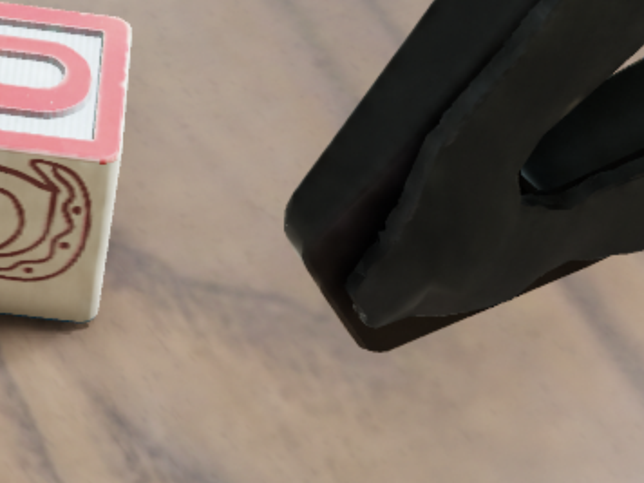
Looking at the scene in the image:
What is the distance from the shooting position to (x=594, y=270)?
0.395 metres

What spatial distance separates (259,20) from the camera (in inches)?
16.75

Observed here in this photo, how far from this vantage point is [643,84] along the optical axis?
0.177 m

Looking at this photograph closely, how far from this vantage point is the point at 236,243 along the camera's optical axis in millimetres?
387

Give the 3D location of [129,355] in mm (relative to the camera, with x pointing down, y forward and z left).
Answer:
(15, 367, 26)

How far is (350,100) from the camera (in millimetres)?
415

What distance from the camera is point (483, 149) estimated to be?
160 millimetres

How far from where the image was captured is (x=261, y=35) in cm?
42.3

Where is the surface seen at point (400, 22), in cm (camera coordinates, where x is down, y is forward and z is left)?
(-3.4, 43.1, -1.2)

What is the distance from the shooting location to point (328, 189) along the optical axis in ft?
0.526

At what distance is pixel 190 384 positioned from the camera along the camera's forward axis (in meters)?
0.365

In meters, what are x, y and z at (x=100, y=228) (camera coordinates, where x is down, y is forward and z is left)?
(-0.002, 0.358, 0.029)

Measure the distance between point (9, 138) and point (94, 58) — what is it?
0.022 m

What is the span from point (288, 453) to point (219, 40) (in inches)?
3.38
